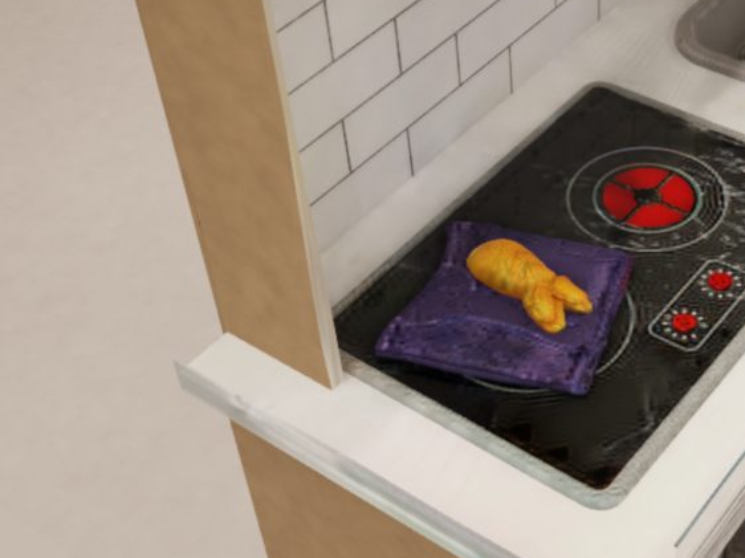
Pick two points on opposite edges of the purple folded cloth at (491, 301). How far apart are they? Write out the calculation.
Physical size ≈ 10.0 cm
Edges: (423, 287), (610, 327)
Size in pixels = √((610 − 423)² + (327 − 287)²) = 191 px
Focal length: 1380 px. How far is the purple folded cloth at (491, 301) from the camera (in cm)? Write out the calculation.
Depth = focal length × physical size / size in pixels = 1380 × 10.0 / 191 = 72.3 cm
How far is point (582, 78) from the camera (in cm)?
87.4
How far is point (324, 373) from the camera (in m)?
0.683
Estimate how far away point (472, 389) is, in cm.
68.1
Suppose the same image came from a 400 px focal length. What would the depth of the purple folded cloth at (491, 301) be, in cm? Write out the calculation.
Depth = focal length × physical size / size in pixels = 400 × 10.0 / 191 = 20.9 cm
